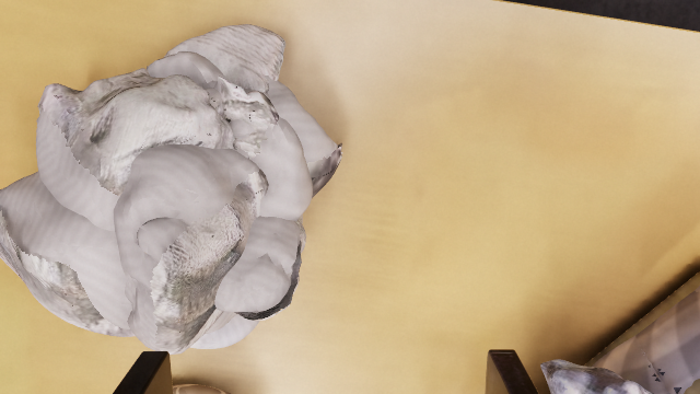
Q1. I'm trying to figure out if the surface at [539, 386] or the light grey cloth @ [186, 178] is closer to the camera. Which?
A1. the light grey cloth @ [186, 178]

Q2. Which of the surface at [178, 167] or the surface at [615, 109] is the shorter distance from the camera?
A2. the surface at [178, 167]

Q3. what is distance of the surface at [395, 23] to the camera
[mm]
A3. 412 millimeters

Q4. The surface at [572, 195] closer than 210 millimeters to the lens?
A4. no

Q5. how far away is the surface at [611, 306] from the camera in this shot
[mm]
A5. 457 millimeters

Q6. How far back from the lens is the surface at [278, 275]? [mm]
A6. 343 millimeters

